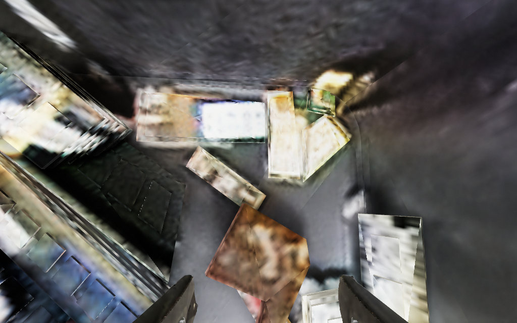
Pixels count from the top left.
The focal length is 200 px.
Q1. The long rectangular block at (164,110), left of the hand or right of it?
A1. Left

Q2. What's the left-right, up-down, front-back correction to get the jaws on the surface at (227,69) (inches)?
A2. Left by 0.7 inches / up by 3.6 inches / forward by 1.7 inches

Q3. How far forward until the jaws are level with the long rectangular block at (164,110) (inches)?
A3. 1.6 inches

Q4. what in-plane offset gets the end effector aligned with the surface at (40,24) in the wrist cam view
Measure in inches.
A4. Left by 3.3 inches / up by 4.1 inches

